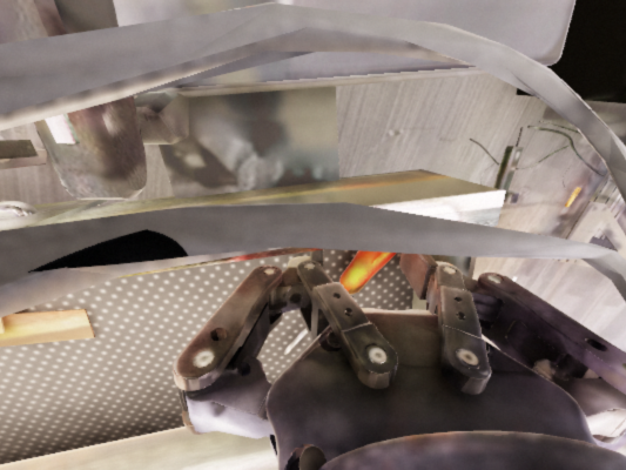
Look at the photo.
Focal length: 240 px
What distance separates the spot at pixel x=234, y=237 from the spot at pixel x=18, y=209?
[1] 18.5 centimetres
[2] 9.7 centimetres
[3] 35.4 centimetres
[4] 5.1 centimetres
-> 1
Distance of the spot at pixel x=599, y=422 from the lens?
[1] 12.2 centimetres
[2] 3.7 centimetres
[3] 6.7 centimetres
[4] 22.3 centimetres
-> 3
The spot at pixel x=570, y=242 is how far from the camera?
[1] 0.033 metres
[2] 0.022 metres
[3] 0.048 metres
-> 3
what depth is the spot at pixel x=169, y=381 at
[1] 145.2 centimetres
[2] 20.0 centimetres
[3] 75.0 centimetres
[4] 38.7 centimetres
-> 2
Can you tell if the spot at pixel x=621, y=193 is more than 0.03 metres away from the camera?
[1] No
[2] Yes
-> 2
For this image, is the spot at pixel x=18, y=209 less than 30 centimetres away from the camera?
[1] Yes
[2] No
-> 1
